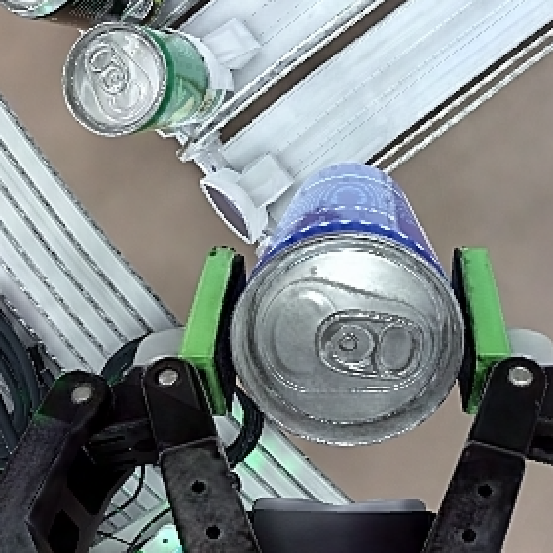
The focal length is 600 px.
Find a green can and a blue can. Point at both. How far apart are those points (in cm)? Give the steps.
Green can: pixel (171, 84), depth ≈ 25.5 cm
Blue can: pixel (326, 274), depth ≈ 12.6 cm
Offset across the image ≈ 10.3 cm
Depth offset = 25.5 - 12.6 = 12.9 cm
Total distance = √(offset across the image² + depth offset²) = √(10.3² + 12.9²) = 16.5 cm
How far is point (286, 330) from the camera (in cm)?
12.9
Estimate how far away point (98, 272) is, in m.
0.56
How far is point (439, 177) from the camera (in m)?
0.40
